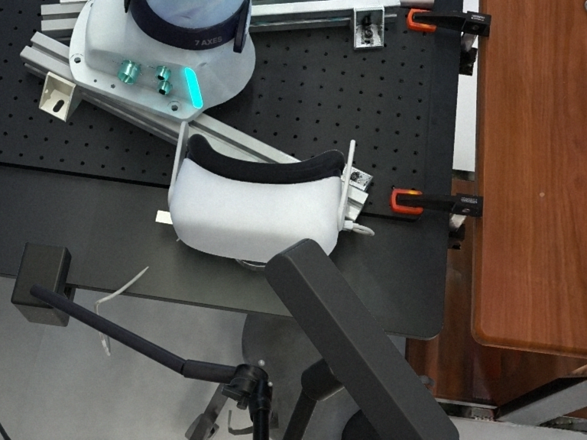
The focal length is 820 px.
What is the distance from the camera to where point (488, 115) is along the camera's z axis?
105.6 centimetres

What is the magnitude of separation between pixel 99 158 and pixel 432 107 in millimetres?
432

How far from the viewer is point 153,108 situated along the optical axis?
966 mm

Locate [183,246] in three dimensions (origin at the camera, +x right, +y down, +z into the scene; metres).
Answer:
(-0.132, 0.032, 0.981)

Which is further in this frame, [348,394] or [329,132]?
[348,394]

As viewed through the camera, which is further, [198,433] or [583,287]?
[198,433]

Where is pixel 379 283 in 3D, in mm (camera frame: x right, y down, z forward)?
(102, 75, 982)

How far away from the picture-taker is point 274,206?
834mm

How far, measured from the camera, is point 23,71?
1.038 metres

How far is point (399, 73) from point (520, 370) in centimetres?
81.5

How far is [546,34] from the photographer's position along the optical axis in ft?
3.640

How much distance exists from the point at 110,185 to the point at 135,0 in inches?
9.30

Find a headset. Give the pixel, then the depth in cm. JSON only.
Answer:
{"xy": [258, 207], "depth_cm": 83.5}

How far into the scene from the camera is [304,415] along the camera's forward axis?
0.589 metres

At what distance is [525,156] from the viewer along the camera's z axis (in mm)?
1038

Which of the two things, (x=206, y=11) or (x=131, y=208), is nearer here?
(x=206, y=11)

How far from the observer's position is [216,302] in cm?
95.9

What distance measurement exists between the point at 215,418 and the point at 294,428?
101.5cm
